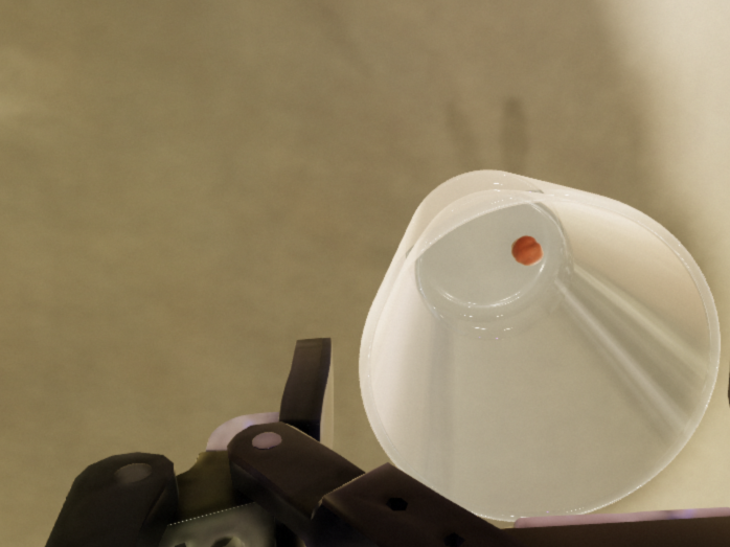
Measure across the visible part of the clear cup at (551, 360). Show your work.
True size: about 7.6 cm
Endpoints: (382, 281), (696, 427)
Apparent size = sqrt((696 - 382)^2 + (427 - 281)^2) = 346 px
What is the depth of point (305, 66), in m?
0.218
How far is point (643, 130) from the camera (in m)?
0.228
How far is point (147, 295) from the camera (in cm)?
23.5
